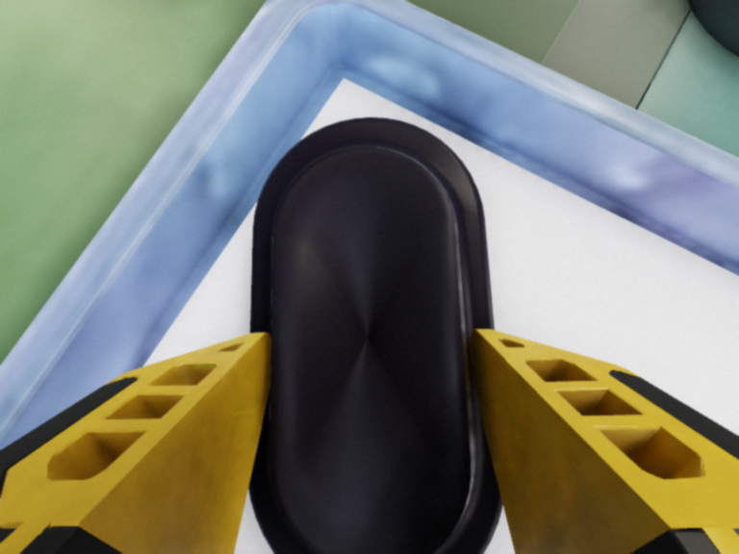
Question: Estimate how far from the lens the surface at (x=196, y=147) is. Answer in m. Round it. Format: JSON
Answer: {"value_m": 0.11}

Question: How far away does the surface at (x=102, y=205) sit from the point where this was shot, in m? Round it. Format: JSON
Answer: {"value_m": 0.14}

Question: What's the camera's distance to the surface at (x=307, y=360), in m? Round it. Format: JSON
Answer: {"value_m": 0.09}

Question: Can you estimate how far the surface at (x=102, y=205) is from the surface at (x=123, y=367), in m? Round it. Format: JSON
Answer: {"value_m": 0.08}

